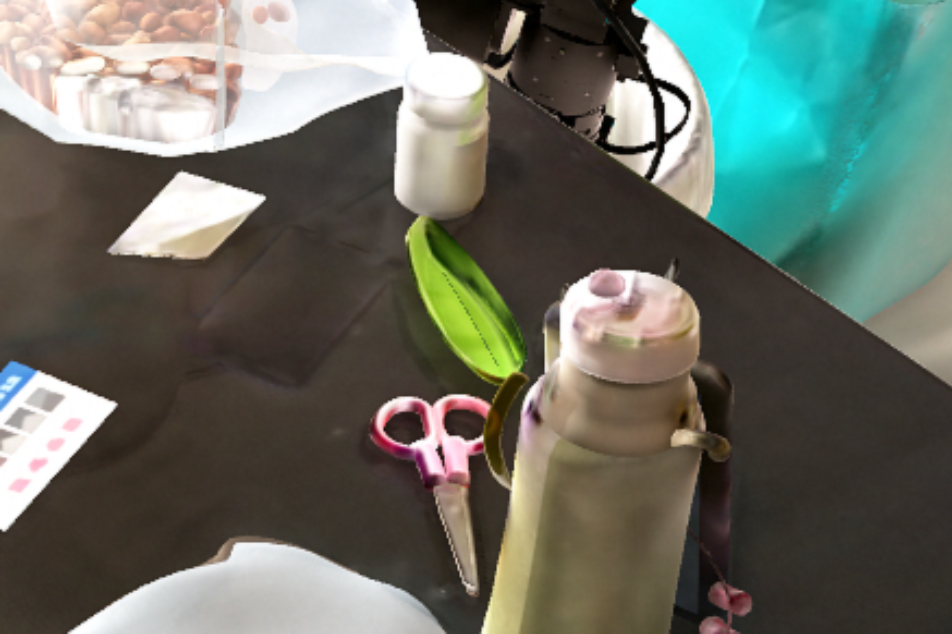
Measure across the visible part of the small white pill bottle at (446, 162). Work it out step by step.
Physical size ~ 4.1 cm
Edge pixels: (396, 159), (485, 165)
Apparent size = sqrt((485 - 396)**2 + (165 - 159)**2) = 89 px
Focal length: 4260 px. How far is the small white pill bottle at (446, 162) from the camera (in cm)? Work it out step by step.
Distance from the camera = focal length * physical size / apparent size = 4260 * 4.1 / 89 = 196.2 cm
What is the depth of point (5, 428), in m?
1.809
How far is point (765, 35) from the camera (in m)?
2.401
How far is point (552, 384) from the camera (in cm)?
160.2
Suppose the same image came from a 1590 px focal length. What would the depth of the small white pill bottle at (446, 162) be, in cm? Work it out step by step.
Distance from the camera = focal length * physical size / apparent size = 1590 * 4.1 / 89 = 73.2 cm
